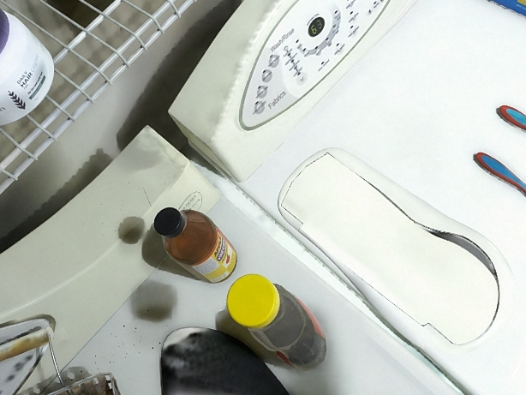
Grasp planning: width of the detergent dispenser lid located at <440, 280>?
10.1 cm
Next: overall length of the detergent dispenser lid located at <440, 280>.
30.4 cm
For the log: distance between the black rounded triangle located at <194, 362> and the detergent dispenser lid located at <440, 280>?
32.3 cm
Depth-wise, the white tub located at <25, 57> or the brown liquid bottle located at <209, 257>: which comes first?
the white tub
